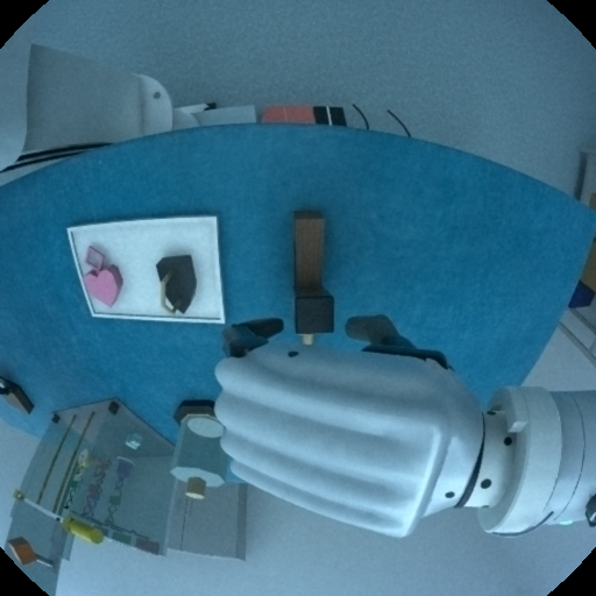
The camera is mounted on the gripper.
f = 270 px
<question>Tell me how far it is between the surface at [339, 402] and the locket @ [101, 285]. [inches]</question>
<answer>10.3</answer>
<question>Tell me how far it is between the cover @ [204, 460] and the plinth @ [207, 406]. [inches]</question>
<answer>3.0</answer>
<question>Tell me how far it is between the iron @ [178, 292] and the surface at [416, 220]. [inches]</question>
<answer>9.1</answer>
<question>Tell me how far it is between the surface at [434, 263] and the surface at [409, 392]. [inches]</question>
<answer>8.7</answer>
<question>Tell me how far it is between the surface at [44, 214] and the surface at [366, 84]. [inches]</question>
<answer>37.4</answer>
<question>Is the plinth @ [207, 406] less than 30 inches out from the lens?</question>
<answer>yes</answer>
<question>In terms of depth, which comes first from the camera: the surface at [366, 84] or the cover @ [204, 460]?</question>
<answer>cover @ [204, 460]</answer>
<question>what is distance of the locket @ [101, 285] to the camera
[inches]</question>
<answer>8.8</answer>
